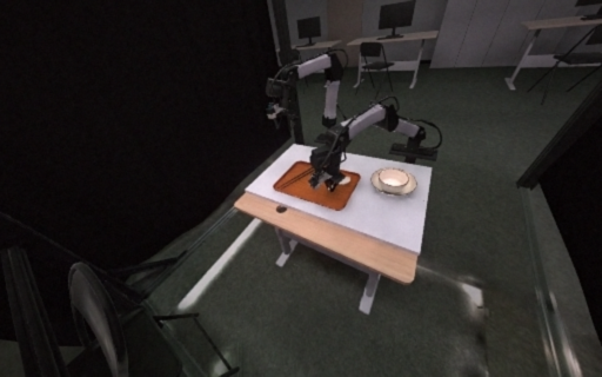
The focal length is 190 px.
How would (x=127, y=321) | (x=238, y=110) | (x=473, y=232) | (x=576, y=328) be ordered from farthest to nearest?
(x=238, y=110), (x=473, y=232), (x=576, y=328), (x=127, y=321)

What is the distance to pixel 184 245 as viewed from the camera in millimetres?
1554

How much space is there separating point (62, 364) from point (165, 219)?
103.6 cm

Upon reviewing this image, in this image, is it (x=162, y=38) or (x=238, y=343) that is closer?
(x=238, y=343)

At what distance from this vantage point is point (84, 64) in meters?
0.928

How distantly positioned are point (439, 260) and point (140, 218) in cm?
197.1

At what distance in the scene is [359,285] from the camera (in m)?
1.157

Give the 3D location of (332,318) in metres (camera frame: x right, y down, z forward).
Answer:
(0.172, 0.719, 1.052)

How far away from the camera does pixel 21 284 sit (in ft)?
2.040

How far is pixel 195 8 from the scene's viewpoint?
1.244 meters

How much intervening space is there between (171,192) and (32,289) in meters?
0.782

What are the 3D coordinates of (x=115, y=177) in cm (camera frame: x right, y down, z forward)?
(-109.1, -6.6, 112.0)

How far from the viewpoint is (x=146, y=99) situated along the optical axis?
115.2 cm

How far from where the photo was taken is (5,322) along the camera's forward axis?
2.274 feet

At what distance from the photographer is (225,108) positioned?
1621mm

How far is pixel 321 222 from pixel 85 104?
1325 mm

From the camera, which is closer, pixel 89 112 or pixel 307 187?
pixel 307 187
